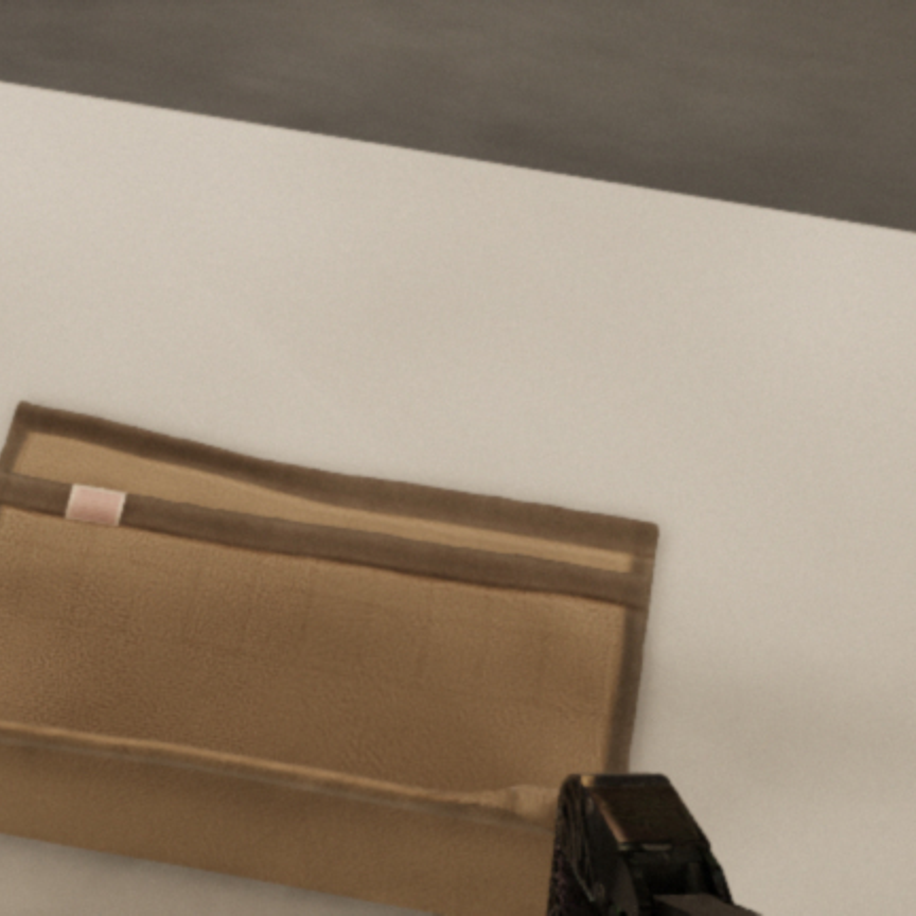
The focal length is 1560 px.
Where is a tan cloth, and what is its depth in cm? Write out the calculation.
Position in the image: (386, 707)
Edge pixels: (147, 860), (224, 449)
Size in the image = sqrt((224 - 147)**2 + (860 - 449)**2) = 418 px
Actual size ~ 20.2 cm
Depth = focal length * actual size / size in the image = 1560 * 20.2 / 418 = 75.4 cm
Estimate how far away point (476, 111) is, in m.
1.78
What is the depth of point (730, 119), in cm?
174.3
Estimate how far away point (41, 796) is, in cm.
66.7
